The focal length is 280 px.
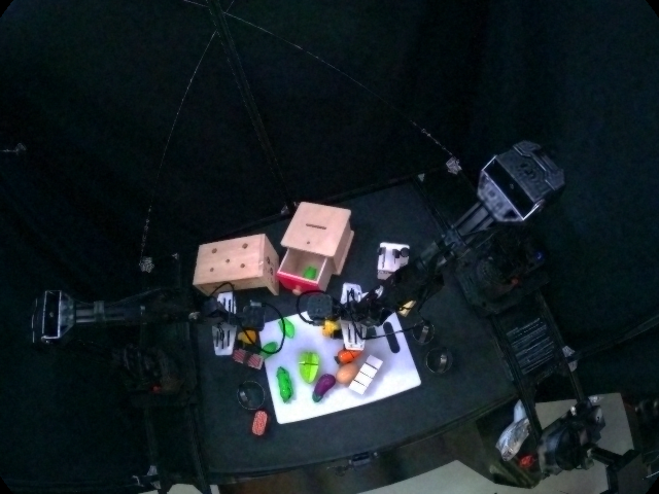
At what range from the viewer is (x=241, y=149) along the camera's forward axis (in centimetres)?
66.7

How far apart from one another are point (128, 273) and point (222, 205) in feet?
1.40

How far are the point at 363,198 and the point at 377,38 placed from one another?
0.51 m

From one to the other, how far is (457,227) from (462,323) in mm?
372

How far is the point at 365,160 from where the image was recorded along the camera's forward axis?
81.4cm

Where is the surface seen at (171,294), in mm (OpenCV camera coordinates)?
(-299, 91, 460)

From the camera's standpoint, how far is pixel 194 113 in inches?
21.29

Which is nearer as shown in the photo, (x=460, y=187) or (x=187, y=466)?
(x=187, y=466)

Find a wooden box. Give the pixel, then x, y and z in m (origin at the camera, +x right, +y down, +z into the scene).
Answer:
[323, 232], at (-0.015, -0.039, 0.719)

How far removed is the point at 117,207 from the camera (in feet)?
2.18

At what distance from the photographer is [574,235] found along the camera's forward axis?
1.621ft

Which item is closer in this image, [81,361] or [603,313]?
[603,313]

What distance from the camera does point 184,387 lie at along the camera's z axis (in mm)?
617

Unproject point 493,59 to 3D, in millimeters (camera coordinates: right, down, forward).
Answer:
(413, -473, 496)

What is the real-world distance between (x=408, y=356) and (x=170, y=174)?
77.8 cm

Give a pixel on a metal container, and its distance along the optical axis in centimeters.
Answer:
(262, 406), 58.6 centimeters

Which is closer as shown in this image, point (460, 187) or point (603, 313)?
point (603, 313)

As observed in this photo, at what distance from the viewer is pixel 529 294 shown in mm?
640

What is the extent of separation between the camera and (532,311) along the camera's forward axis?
2.014ft
